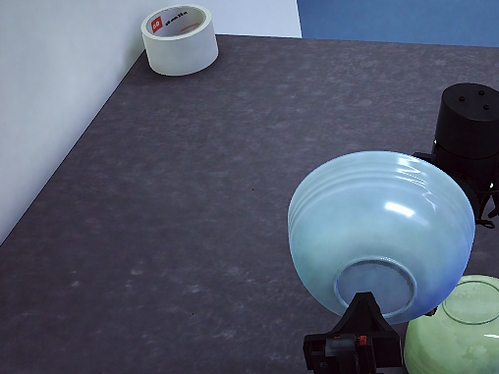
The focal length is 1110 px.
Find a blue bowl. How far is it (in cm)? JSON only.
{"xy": [359, 209], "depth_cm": 80.0}
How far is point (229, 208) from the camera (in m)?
1.363
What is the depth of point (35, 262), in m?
1.326
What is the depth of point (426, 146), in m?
1.415
